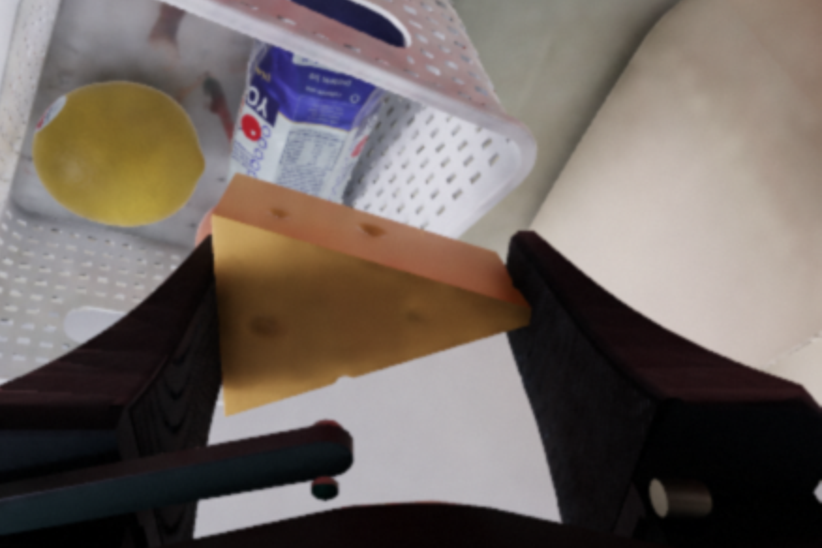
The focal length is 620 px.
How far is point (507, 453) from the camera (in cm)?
35.1
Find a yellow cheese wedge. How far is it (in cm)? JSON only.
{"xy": [336, 312], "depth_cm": 13.0}
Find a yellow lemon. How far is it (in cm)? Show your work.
Position in the image: (152, 151)
Edge pixels: (41, 180), (195, 129)
Span in pixels = √((195 − 41)² + (180 − 129)²) = 162 px
Actual span ≈ 5.9 cm
Depth = focal length × actual span / span in pixels = 620 × 5.9 / 162 = 22.6 cm
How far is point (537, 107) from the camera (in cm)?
29.4
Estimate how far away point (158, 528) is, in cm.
9.2
